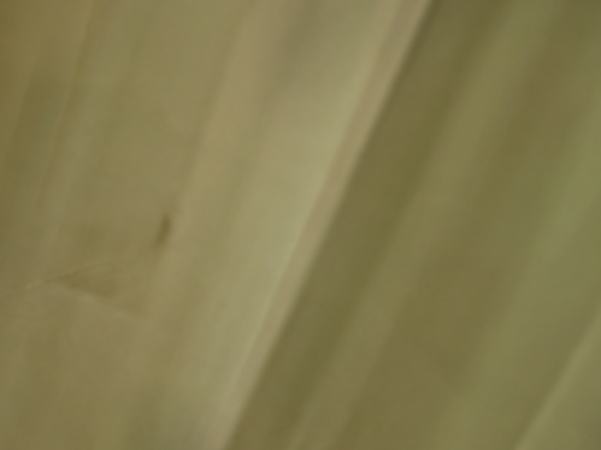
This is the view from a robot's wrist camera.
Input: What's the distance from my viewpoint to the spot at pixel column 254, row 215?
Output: 20.7 cm
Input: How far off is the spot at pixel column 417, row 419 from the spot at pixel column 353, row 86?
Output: 7.2 cm
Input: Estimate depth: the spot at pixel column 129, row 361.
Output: 22.3 cm
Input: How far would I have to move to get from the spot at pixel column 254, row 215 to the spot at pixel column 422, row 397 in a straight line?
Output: 5.2 cm
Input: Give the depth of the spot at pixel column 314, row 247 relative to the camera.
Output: 20.6 cm
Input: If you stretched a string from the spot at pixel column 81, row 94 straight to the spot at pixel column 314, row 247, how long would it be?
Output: 5.8 cm
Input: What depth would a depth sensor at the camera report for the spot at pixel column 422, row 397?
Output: 21.0 cm
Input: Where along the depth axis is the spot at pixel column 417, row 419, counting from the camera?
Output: 21.2 cm
